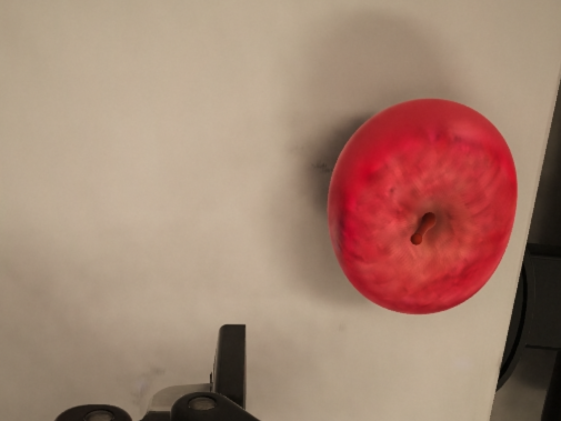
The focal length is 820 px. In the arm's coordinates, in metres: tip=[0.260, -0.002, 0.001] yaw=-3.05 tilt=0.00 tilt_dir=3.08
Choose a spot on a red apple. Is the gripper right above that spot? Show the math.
Red apple: pixel (387, 201)
Going straight down, the gripper lands at: (379, 254)
Error right in the image ≈ 0.002 m
Error up in the image ≈ 0.019 m
Image right, in the arm's axes = (cos(yaw), sin(yaw)) = (cos(-3.05), sin(-3.05)) = (-0.996, -0.091)
Image up, in the arm's axes = (-sin(yaw), cos(yaw)) = (0.091, -0.996)
Move = error right × image right + error up × image up = 0.002 × (-0.996, -0.091) + 0.019 × (0.091, -0.996) = (0.000, -0.019) m
Target = tip + move = (0.260, -0.002) + (0.000, -0.019) = (0.260, -0.021) m
Length of the move = √(0.000² + (-0.019)²) = 0.019 m
Lined up (within 0.02 m)? 0.019 < 0.02, so yes
